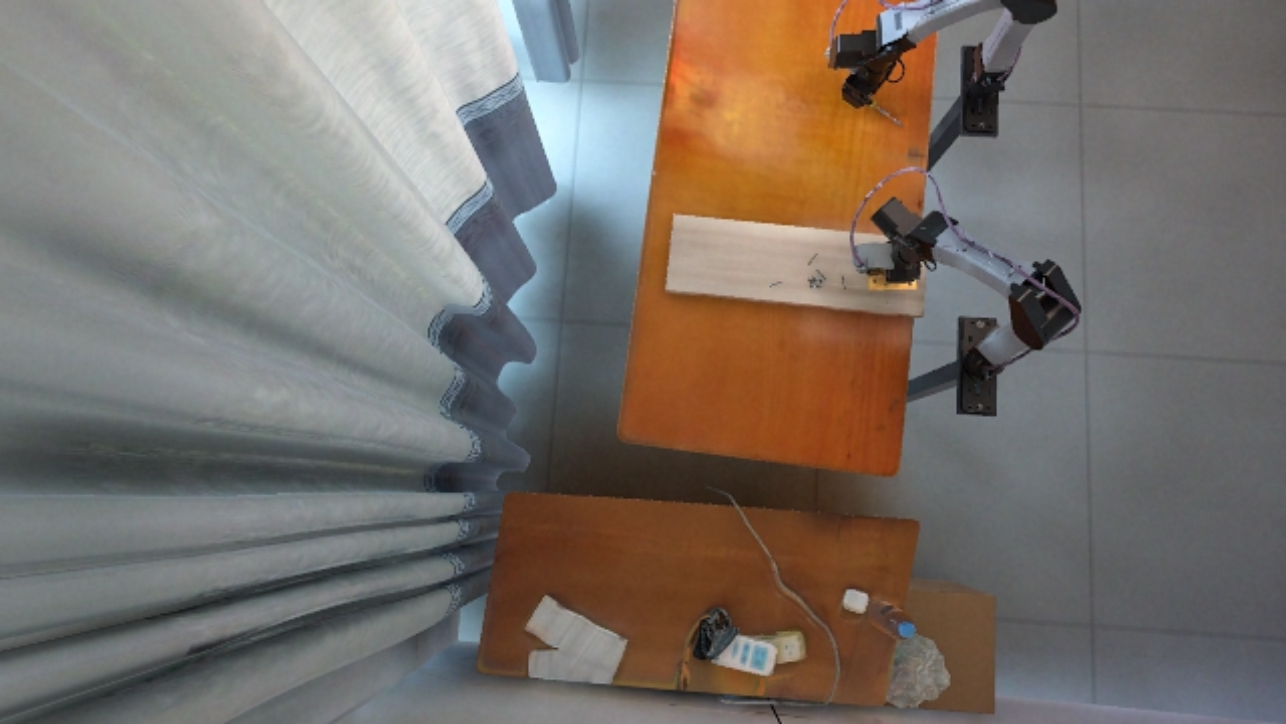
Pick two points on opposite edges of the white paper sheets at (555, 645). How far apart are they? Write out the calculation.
Actual size ≈ 22.9 cm
Endpoints: (524, 628), (612, 676)
Size in pixels = √((612 − 524)² + (676 − 628)²) = 100 px
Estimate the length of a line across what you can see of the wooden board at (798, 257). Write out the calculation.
Actual size ≈ 16.7 cm
Endpoints: (794, 303), (802, 227)
Size in pixels = √((802 − 794)² + (303 − 227)²) = 76 px
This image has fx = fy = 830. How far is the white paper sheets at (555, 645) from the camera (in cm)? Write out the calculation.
Distance = focal length × actual size ÷ size in pixels = 830 × 22.9 ÷ 100 = 190.1 cm
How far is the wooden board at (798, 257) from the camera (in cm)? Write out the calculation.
Distance = focal length × actual size ÷ size in pixels = 830 × 16.7 ÷ 76 = 182.4 cm
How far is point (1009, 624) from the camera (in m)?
2.380
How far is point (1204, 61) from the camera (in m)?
2.651
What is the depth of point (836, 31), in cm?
188.5
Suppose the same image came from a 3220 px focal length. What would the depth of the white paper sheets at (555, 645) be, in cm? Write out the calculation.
Distance = focal length × actual size ÷ size in pixels = 3220 × 22.9 ÷ 100 = 737.4 cm
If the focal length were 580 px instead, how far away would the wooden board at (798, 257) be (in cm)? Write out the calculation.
Distance = focal length × actual size ÷ size in pixels = 580 × 16.7 ÷ 76 = 127.4 cm
